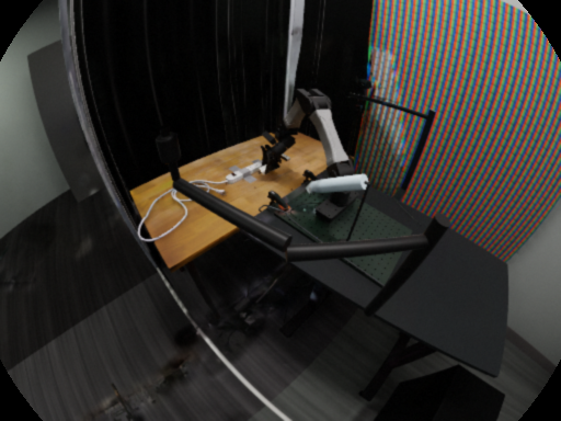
What distance is the surface at (x=172, y=241) from the camera at? A rough figure will do.
Roughly 76 centimetres
Would you say the surface at (x=135, y=334) or the surface at (x=134, y=266) is farther from the camera?
The surface at (x=134, y=266)
Can you tell how far the surface at (x=354, y=311) is from the camera? A rough figure will do.
Roughly 131 centimetres
